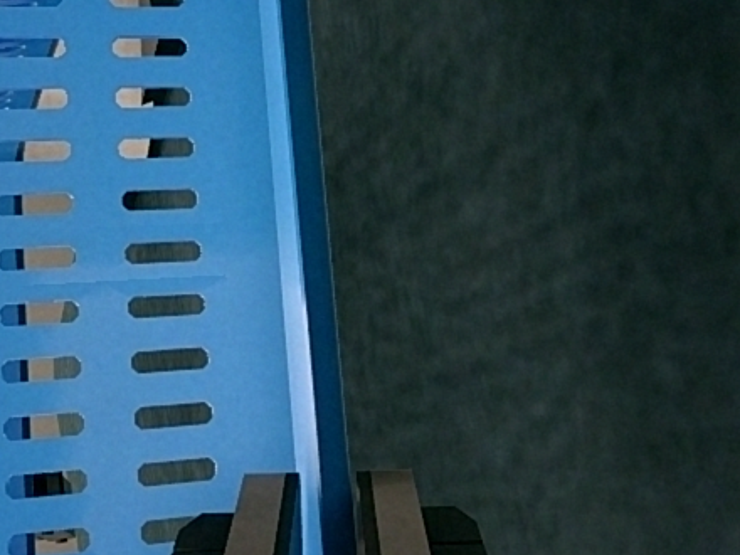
At what distance from the camera does the surface at (x=554, y=483) appear? Measure in inches. No need to be exact. Return JSON. Answer: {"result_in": 11}
Depth-wise, the surface at (x=167, y=182) or the surface at (x=722, y=367): which comes first? Return JSON. Answer: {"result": "surface at (x=167, y=182)"}
Give me the depth of the surface at (x=602, y=438). Measure in inches. No need to be exact. Return JSON. Answer: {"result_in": 10}
What is the distance between the camera and the surface at (x=281, y=31)? Measure in inches. No need to be exact. Return JSON. Answer: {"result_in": 6}
